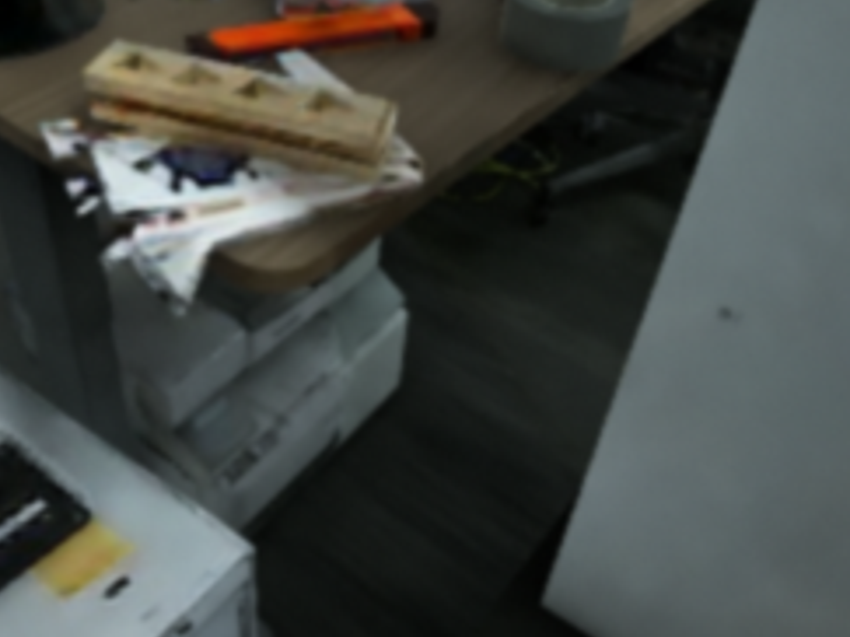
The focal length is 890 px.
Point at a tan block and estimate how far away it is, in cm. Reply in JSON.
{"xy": [218, 120], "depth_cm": 62.4}
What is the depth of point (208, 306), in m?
1.14
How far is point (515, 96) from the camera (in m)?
0.73
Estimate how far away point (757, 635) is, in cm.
52.1
